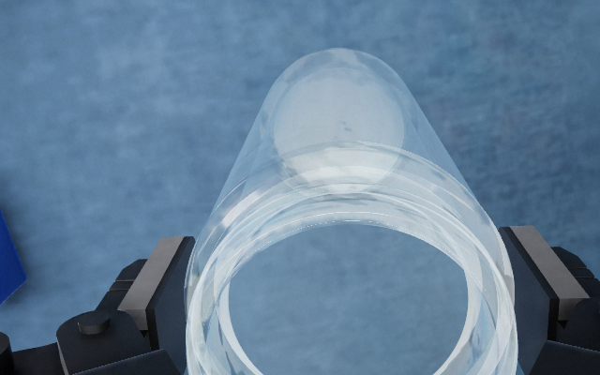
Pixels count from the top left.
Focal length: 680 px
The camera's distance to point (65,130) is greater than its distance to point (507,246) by 7.1 in.
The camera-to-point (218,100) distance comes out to 12.3 in.
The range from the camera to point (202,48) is 12.1 in.
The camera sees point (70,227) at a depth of 13.2 in.
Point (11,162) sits 12.9 in from the camera.
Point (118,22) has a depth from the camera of 12.0 in.
